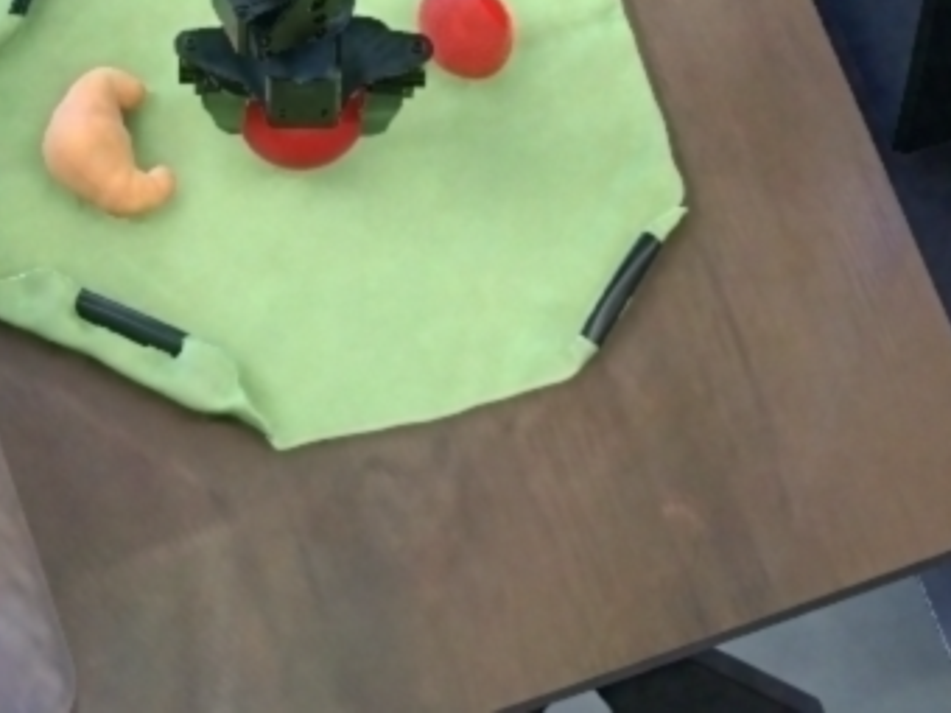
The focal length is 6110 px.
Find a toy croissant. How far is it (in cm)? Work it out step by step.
Position in the image: (102, 177)
Edge pixels: (80, 78), (126, 217)
Apparent span = √((126 - 80)² + (217 - 78)²) = 146 px
Actual span ≈ 6.2 cm
Distance = focal length × actual span / apparent span = 6110 × 6.2 / 146 = 259.5 cm
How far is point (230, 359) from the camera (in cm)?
243.6
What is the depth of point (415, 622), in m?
2.405
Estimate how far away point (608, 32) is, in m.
2.509
